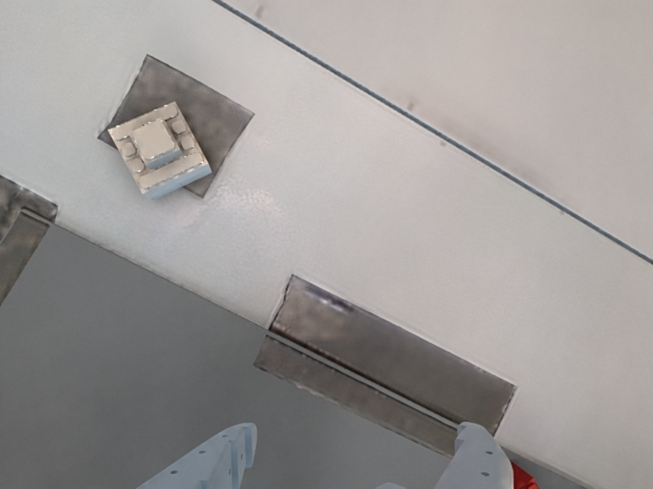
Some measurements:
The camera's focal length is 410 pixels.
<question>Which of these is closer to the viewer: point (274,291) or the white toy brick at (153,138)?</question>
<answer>white toy brick at (153,138)</answer>
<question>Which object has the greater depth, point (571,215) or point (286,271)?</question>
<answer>point (571,215)</answer>
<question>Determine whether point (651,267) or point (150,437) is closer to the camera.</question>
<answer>point (150,437)</answer>
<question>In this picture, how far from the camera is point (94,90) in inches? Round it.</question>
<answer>8</answer>
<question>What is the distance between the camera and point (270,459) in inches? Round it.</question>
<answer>8</answer>
